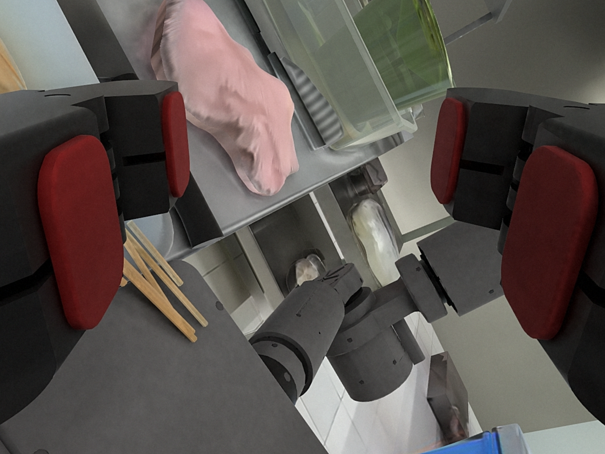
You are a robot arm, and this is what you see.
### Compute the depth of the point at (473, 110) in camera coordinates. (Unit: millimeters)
Maybe 126 mm.

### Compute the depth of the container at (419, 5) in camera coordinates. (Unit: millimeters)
Maybe 556 mm.

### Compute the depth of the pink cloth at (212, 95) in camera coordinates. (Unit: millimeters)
Maybe 308 mm.

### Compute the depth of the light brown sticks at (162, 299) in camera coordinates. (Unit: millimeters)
Maybe 180 mm.

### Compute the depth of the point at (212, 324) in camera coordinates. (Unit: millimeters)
Maybe 208 mm.

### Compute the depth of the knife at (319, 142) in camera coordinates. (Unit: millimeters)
Maybe 541 mm.

